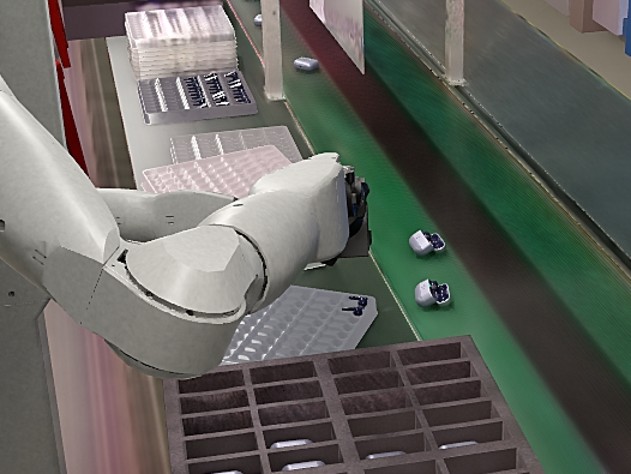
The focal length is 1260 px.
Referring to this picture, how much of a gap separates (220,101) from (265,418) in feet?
4.508

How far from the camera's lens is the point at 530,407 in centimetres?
177.3

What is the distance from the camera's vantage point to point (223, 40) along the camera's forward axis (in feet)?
10.270

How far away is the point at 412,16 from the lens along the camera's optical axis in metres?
3.586

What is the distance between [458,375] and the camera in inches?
68.43

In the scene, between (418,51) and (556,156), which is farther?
(418,51)

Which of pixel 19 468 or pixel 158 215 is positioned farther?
pixel 158 215

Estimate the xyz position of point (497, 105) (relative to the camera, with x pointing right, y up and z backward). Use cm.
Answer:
(41.9, 30.4, -289.9)

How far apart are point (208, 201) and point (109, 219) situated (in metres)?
0.769

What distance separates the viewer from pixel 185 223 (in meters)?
1.876

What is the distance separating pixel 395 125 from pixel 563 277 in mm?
789

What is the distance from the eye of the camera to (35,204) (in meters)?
1.094

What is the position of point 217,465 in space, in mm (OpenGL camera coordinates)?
(-121, -281, -1555)

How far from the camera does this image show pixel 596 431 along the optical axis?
5.623 feet

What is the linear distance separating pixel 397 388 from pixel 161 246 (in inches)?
26.97

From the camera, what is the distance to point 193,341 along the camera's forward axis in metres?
1.052

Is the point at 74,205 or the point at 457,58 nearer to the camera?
the point at 74,205
